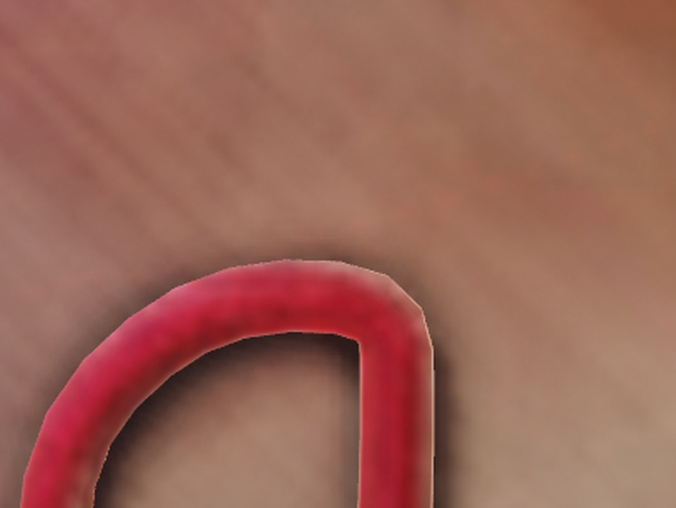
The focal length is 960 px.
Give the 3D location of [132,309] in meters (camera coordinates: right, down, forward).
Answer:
(-0.024, 0.006, 0.110)

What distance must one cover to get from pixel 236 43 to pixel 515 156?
35mm

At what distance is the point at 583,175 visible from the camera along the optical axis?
4.49 inches

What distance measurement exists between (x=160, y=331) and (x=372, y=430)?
25mm

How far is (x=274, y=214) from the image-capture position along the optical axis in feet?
0.365

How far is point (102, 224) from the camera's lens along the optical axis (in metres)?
0.110

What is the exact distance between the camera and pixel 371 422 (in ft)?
0.347

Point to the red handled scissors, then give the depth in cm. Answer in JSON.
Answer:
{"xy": [146, 359], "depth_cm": 10.2}

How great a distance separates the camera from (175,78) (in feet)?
0.364

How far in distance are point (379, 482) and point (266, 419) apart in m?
0.015

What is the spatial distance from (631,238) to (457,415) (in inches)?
1.13

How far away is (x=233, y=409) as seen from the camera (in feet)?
0.363

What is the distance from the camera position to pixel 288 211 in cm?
11.2

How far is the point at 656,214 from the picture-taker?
0.114 m

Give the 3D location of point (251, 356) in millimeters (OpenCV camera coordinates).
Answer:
(-10, 12, 111)
